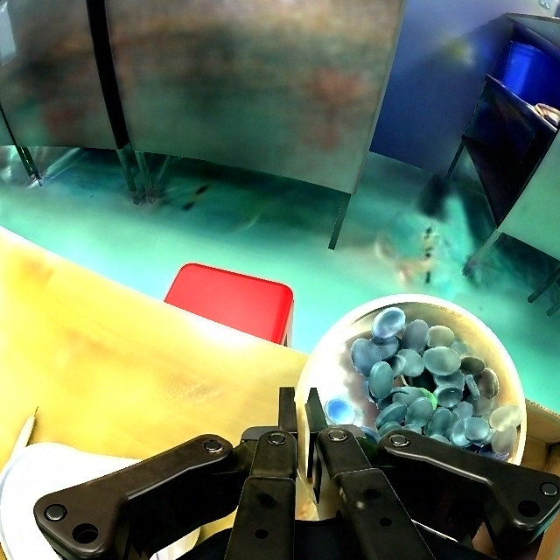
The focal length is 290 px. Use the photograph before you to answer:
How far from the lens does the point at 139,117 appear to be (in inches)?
39.87

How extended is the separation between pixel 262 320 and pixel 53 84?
1496 mm

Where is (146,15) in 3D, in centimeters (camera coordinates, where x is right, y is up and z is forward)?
(-46.9, 93.0, 63.1)

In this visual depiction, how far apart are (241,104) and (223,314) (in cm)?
74.2

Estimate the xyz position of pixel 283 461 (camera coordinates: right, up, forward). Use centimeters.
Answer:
(0.1, -4.8, 6.6)

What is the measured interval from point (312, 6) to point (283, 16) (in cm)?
9.2

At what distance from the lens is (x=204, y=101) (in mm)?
901

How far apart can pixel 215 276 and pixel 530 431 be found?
65.3cm

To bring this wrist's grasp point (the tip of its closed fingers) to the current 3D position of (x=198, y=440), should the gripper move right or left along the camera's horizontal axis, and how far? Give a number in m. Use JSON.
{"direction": "left", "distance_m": 0.032}

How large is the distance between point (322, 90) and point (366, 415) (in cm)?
91.9

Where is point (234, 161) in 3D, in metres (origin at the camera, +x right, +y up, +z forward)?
(-0.186, 0.479, 1.091)

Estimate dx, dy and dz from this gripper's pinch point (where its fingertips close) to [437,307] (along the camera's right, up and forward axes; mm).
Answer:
(74, 43, 12)

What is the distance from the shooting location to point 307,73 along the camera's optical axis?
0.730m

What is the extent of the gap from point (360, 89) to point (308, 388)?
906mm

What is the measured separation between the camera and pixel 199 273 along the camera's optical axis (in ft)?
2.174

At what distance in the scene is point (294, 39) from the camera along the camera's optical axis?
0.650 m

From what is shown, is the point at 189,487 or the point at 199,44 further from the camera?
the point at 199,44

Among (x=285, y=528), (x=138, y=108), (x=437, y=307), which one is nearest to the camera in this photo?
(x=285, y=528)

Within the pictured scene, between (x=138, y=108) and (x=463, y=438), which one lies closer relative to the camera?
(x=463, y=438)

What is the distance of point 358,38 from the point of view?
0.595m

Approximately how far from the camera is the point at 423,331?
134 mm

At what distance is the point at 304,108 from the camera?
2.740 feet

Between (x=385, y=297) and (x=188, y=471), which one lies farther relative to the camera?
(x=385, y=297)

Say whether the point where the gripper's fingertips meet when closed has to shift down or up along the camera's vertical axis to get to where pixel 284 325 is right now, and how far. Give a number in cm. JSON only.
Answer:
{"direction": "down", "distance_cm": 3.8}

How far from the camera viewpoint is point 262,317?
60.8cm

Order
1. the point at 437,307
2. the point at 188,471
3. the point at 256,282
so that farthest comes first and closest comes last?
the point at 256,282 → the point at 437,307 → the point at 188,471

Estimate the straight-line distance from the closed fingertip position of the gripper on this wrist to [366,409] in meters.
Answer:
0.043
